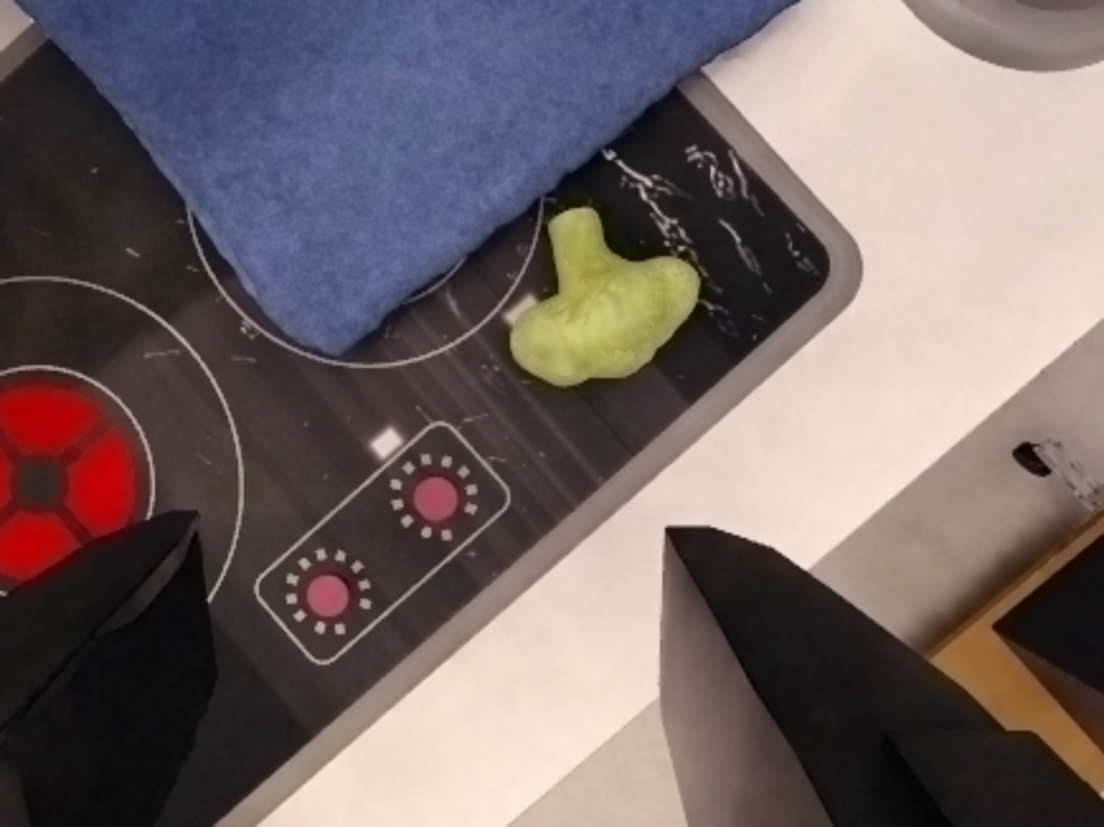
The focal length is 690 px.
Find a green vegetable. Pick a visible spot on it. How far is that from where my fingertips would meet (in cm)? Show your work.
Where the fingertips would meet: pixel (439, 596), depth ≈ 8.6 cm
Green vegetable: pixel (590, 333), depth ≈ 14.7 cm
Forward = object depth - fingertip depth = 14.7 - 8.6 = 6.1 cm
Right of the fingertips ≈ 2.8 cm
Down from the fingertips ≈ -3.5 cm
Straight-line distance = sqrt(forward^2 + right^2 + down^2) = sqrt(6.1^2 + 2.8^2 + (-3.5)^2) = 7.6 cm
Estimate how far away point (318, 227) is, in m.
0.160
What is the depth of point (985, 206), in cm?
17.2
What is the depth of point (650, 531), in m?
0.176
